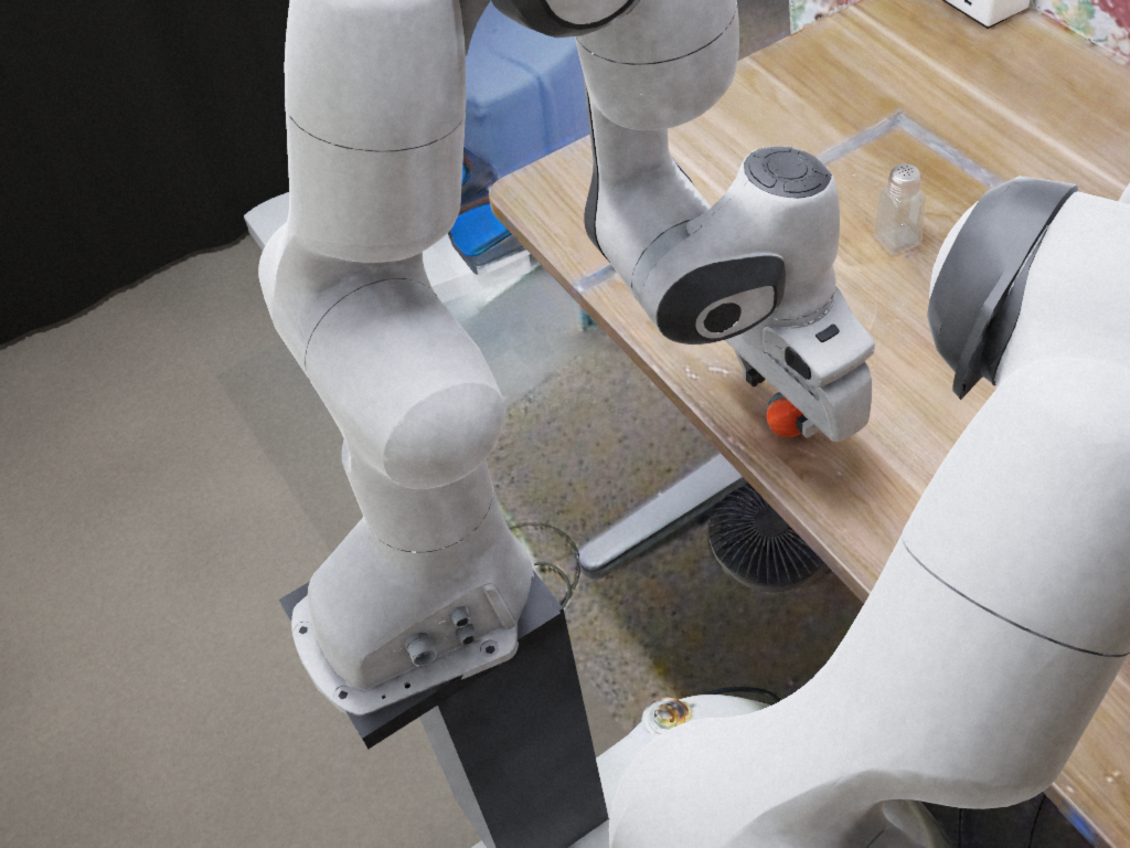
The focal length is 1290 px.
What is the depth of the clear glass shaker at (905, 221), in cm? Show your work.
Actual span ≈ 5.0 cm
Endpoints: (876, 217), (923, 224)
Span in the image = √((923 - 876)² + (224 - 217)²) = 48 px
Depth = focal length × actual span / span in the image = 1290 × 5.0 / 48 = 134.4 cm
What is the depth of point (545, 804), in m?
1.431
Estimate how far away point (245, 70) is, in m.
2.597
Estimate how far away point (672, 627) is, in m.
2.122
